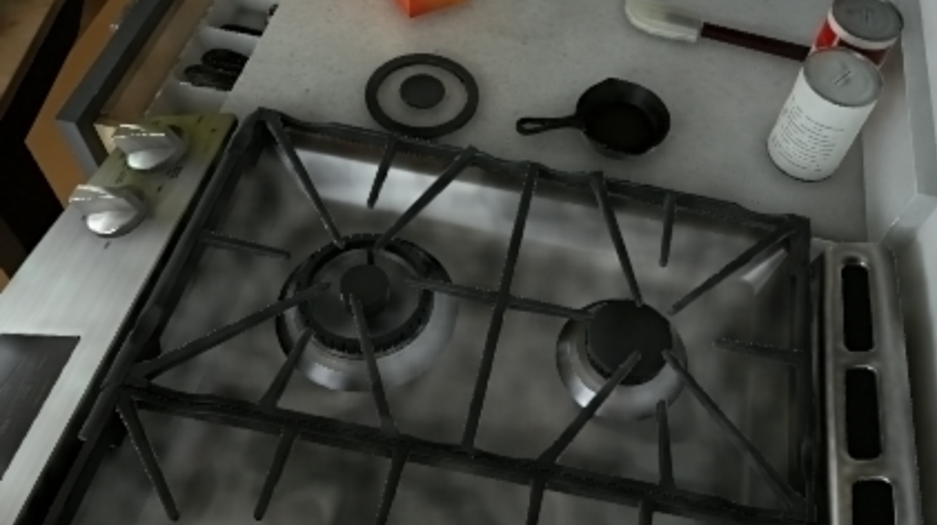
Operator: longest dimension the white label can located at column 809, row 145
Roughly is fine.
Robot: ~0.13 m
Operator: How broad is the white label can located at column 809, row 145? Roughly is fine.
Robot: ~0.07 m
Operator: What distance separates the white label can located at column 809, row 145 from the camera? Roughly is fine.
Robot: ~0.81 m
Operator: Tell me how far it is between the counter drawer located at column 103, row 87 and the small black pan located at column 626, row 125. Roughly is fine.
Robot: ~0.54 m
